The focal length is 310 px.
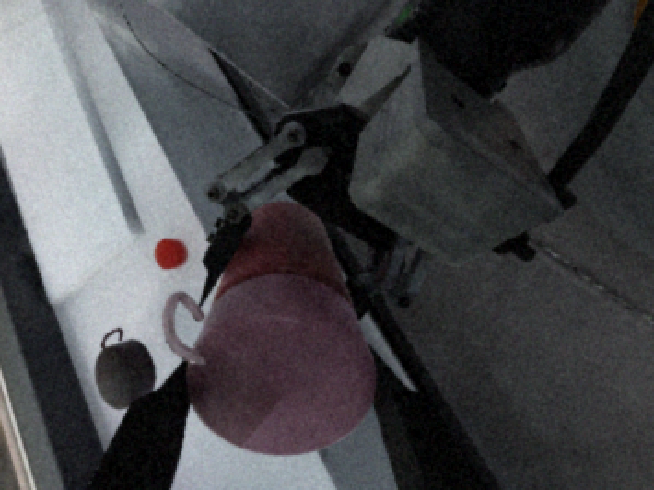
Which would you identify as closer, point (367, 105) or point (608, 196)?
point (367, 105)

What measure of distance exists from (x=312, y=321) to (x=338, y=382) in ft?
0.083

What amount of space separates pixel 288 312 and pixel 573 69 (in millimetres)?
414

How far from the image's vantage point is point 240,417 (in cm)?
10.4

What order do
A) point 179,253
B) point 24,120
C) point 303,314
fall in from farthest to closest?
point 24,120 → point 179,253 → point 303,314

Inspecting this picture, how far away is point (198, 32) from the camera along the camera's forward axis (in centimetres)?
40.7

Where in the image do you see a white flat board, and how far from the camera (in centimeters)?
(35,46), 34.8 centimeters

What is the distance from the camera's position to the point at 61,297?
351 mm

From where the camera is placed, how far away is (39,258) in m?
0.359

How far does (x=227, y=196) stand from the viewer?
0.474 feet

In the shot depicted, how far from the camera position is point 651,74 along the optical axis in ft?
0.977

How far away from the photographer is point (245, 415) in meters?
0.104

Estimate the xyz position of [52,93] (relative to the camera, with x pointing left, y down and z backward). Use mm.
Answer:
(343, -188, -337)

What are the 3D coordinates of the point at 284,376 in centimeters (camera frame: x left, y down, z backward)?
(1.5, 4.4, -10.0)

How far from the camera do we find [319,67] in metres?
0.631

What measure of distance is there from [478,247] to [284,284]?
60mm

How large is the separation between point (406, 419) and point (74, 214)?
412mm

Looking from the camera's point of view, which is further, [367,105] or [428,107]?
[367,105]
